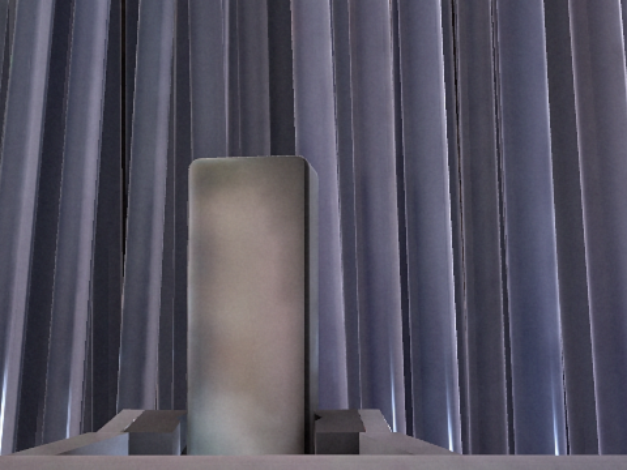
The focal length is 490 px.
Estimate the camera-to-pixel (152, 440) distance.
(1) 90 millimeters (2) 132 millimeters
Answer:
1
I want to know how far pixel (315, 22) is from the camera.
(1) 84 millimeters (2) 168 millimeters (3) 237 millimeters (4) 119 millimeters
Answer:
4
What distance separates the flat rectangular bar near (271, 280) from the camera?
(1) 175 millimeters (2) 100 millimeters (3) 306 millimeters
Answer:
2
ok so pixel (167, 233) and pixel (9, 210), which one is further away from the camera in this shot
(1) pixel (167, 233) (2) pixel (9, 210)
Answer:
1
